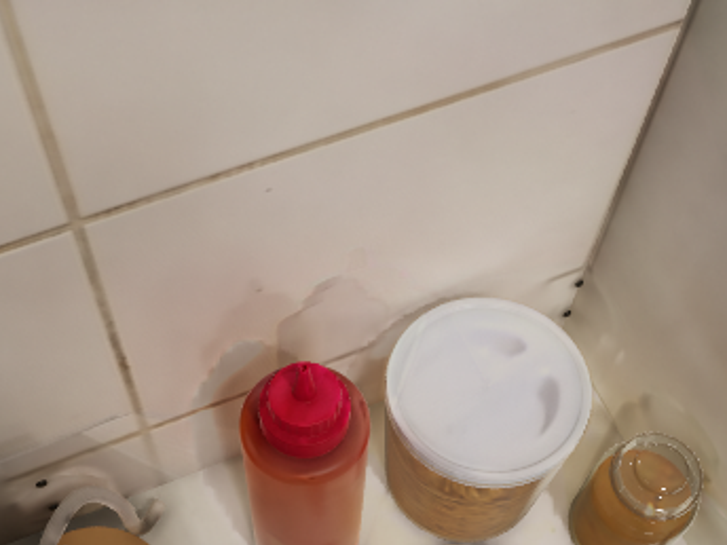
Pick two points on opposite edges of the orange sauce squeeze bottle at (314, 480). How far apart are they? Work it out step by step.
Real size ≈ 7.6 cm
Opposite edges: (245, 480), (365, 480)
Size in pixels = 365 - 245 = 120 px
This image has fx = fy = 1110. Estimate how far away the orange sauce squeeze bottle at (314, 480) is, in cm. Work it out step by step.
Distance from the camera = focal length * real size / size in pixels = 1110 * 7.6 / 120 = 70.3 cm
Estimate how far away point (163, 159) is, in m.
0.550
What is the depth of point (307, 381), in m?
0.616
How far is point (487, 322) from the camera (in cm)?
78.5
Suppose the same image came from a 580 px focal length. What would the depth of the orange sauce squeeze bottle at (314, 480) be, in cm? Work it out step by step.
Distance from the camera = focal length * real size / size in pixels = 580 * 7.6 / 120 = 36.7 cm
